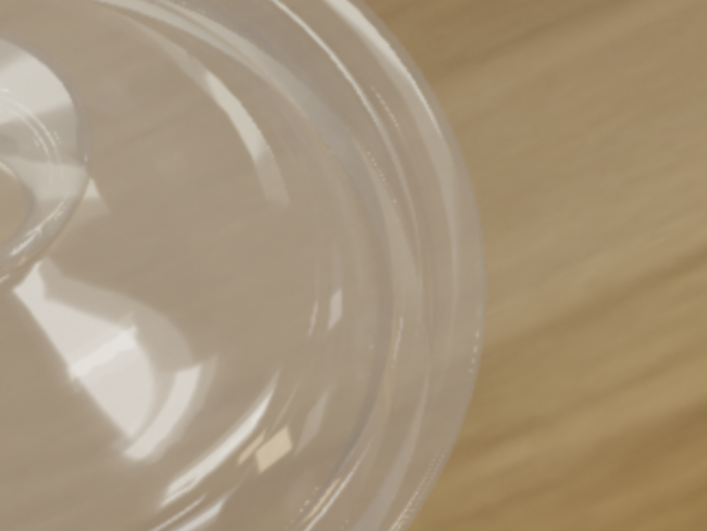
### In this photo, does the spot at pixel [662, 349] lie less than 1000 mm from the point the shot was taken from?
Yes

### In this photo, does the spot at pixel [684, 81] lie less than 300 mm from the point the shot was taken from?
No

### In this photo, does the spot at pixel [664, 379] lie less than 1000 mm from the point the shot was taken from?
Yes

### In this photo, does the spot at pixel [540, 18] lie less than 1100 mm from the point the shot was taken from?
Yes

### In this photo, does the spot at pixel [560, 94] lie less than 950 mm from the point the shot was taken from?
Yes

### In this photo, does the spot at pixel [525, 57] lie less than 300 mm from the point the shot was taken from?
No

